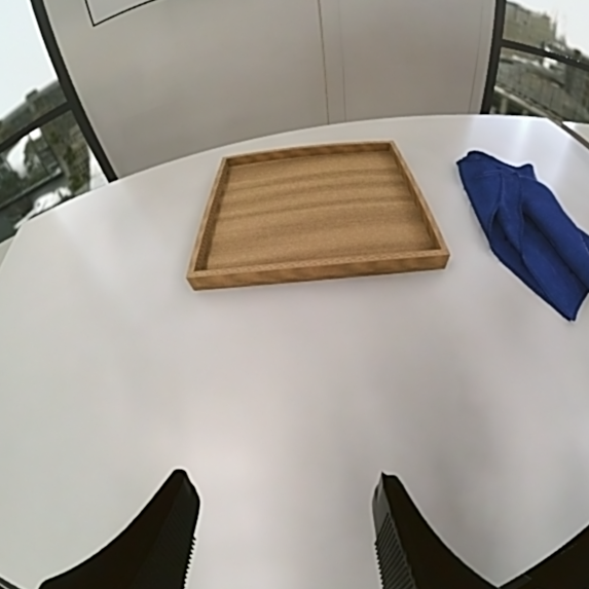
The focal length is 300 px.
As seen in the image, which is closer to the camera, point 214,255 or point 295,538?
point 295,538

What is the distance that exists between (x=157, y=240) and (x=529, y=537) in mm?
556

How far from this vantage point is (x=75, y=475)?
0.224 m

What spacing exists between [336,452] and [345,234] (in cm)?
23.8

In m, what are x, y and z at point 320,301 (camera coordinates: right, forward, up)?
(0.026, 0.313, -0.007)

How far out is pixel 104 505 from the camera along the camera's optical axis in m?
0.207

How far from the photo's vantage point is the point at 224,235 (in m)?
0.377

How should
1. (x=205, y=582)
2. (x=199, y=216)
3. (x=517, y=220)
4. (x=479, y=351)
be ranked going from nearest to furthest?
(x=205, y=582)
(x=479, y=351)
(x=517, y=220)
(x=199, y=216)

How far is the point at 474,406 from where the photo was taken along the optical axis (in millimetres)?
226

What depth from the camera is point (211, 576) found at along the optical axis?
0.560 feet

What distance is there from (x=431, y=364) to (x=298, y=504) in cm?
16.9

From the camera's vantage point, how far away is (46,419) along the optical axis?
0.857ft

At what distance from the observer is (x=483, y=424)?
0.707ft

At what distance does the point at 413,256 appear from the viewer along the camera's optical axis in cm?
29.9

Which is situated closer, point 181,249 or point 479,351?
point 479,351

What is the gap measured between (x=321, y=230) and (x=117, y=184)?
0.466 metres

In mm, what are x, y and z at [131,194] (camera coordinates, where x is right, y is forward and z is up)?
(-312, 497, 184)
